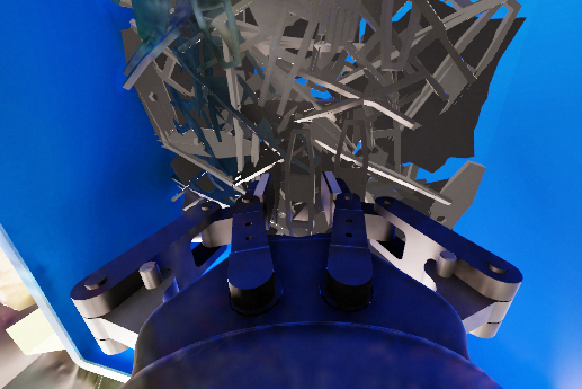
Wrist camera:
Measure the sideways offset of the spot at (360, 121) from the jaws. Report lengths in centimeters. right 4.0
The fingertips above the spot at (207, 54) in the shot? no
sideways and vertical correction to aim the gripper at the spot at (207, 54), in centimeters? left 6.0, up 8.3
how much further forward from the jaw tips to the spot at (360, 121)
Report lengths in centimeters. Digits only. 0.6
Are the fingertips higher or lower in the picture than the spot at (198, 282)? higher
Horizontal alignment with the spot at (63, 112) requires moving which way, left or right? left
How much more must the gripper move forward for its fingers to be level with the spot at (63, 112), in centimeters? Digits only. 0.6
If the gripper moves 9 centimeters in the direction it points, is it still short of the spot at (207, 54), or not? no
